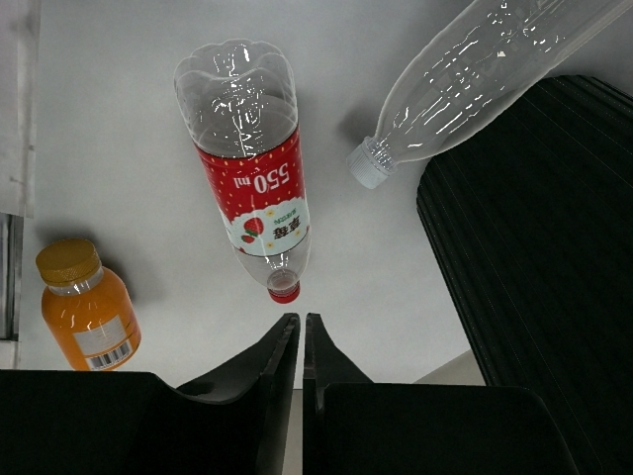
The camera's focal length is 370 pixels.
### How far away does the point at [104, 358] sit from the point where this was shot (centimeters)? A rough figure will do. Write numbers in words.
Thirty-two centimetres

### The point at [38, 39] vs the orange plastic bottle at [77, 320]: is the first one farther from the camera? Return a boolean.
False

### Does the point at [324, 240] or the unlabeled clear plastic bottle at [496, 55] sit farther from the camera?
The point at [324, 240]

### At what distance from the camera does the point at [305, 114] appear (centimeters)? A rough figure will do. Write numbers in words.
Twenty-six centimetres

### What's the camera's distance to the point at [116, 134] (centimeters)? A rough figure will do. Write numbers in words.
Twenty-four centimetres

